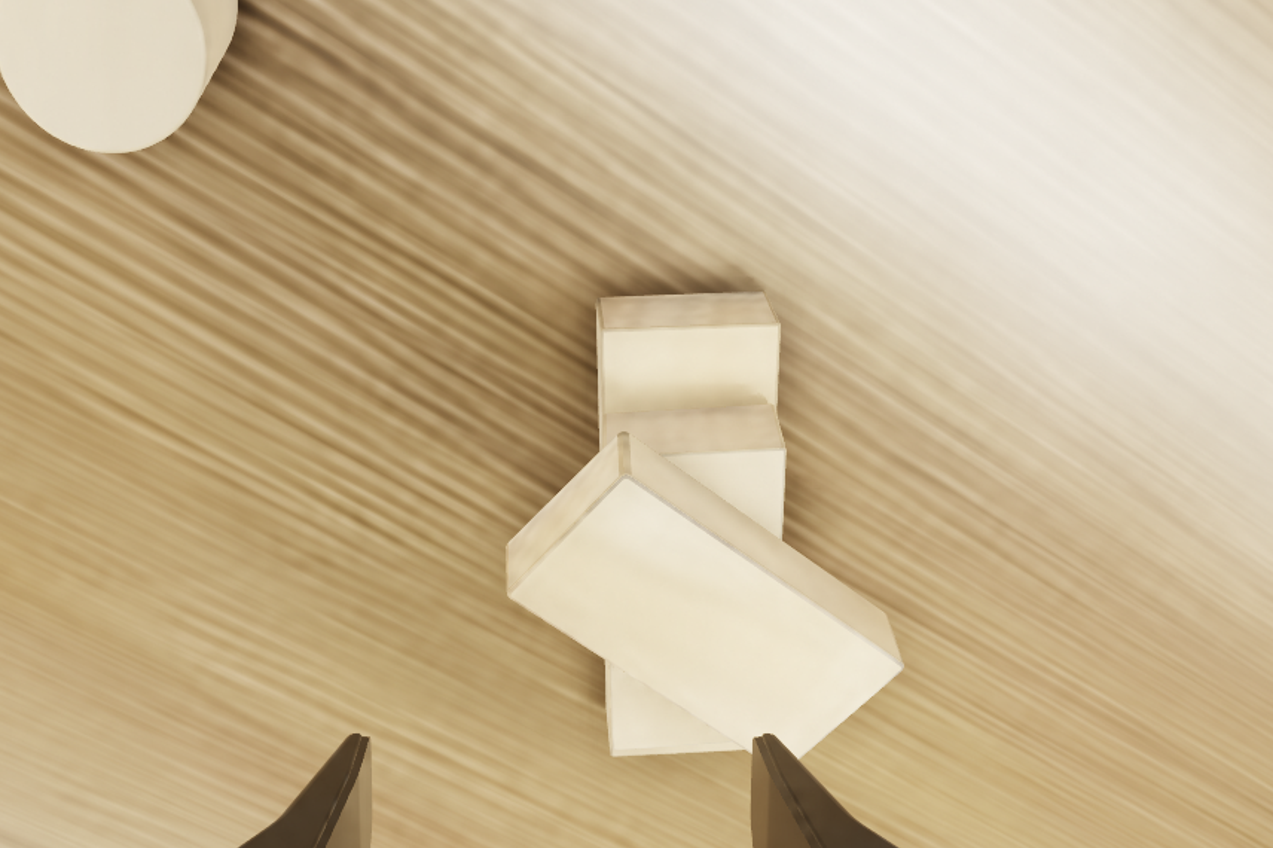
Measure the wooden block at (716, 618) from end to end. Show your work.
Physical size ≈ 6.3 cm
Endpoints: (549, 501), (851, 713)
Size in pixels = √((851 − 549)² + (713 − 501)²) = 369 px
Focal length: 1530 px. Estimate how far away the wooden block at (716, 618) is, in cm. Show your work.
Depth = focal length × physical size ÷ size in pixels = 1530 × 6.3 ÷ 369 = 26.1 cm
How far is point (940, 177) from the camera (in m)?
0.253
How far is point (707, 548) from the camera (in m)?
0.238
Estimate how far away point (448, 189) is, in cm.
25.3
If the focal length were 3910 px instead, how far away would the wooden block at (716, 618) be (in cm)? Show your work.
Depth = focal length × physical size ÷ size in pixels = 3910 × 6.3 ÷ 369 = 66.8 cm
